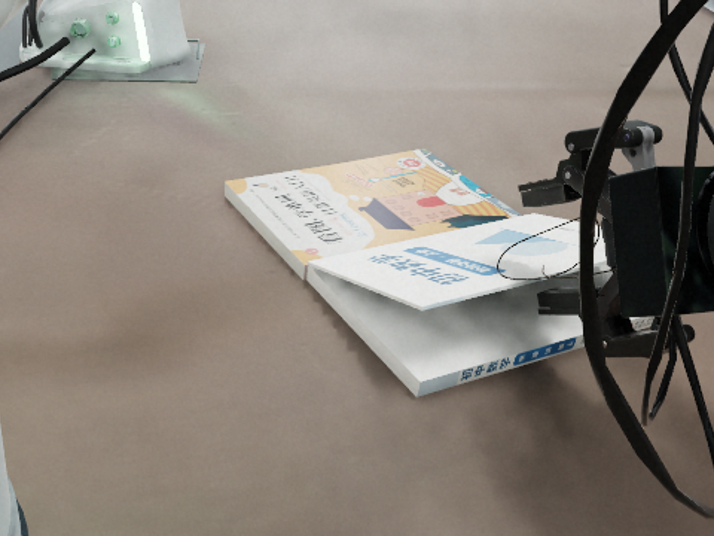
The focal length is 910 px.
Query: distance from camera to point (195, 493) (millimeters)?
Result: 531 millimeters, roughly.
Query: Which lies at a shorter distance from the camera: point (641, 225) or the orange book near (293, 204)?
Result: Point (641, 225) sits closer.
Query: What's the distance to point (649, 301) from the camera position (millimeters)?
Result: Around 485 millimeters.
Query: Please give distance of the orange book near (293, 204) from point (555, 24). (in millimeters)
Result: Roughly 860 millimeters.
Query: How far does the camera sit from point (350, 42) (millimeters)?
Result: Maybe 1355 millimeters.
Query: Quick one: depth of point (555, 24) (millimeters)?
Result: Around 1519 millimeters.
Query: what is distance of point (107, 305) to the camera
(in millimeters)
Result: About 696 millimeters.
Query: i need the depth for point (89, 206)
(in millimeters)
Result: Roughly 838 millimeters from the viewpoint.
